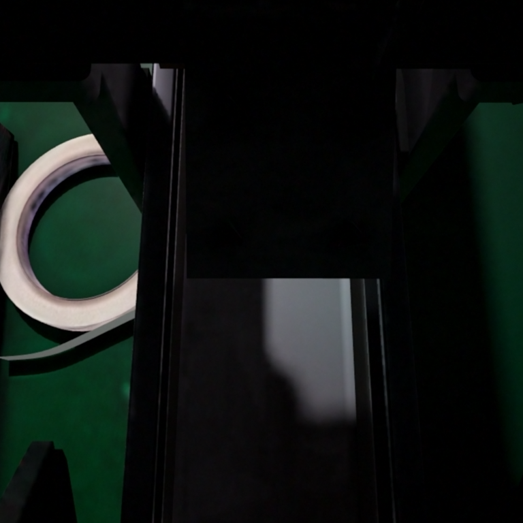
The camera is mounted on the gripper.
Q: How big is the gap between the gripper tips and the white tape roll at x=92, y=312 in centimeters?
A: Approximately 17.5 centimetres
Q: How big is the gap between the gripper tips and the surface at x=144, y=156 in centimeters?
A: Approximately 8.0 centimetres
Q: How big is the gap between the gripper tips and the surface at x=7, y=150 in centimeters?
A: Approximately 26.5 centimetres
Q: How big is the gap between the gripper tips and the surface at x=150, y=141 in centimeters?
A: Approximately 8.1 centimetres
